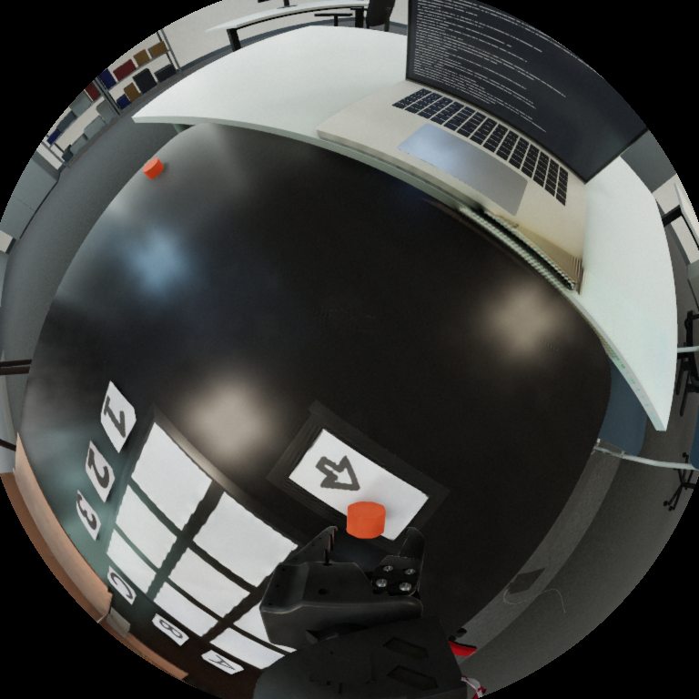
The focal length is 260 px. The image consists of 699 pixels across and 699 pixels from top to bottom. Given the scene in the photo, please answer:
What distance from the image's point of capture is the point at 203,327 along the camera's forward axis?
0.701ft

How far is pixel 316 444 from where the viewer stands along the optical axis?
0.650ft

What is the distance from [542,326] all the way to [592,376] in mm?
102

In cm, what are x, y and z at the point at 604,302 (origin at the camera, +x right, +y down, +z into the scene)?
(32.7, -6.0, 20.7)

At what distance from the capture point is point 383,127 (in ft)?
0.742

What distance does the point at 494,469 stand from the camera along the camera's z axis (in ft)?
0.633

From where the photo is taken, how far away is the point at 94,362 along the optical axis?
0.208 m

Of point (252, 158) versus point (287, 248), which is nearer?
point (287, 248)

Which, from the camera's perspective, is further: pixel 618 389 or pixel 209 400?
pixel 618 389

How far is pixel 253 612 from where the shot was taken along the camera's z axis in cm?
16.3

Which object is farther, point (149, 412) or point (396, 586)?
point (149, 412)

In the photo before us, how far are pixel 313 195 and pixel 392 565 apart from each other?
1.004 ft

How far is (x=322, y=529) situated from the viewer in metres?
0.186

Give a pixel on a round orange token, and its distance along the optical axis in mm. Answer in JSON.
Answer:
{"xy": [369, 525], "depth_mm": 159}

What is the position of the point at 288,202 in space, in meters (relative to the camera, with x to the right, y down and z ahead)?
(-0.064, -0.155, 0.234)

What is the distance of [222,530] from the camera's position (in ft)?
0.598

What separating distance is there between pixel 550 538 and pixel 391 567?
155.8 centimetres

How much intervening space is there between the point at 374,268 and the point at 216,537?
30.3cm
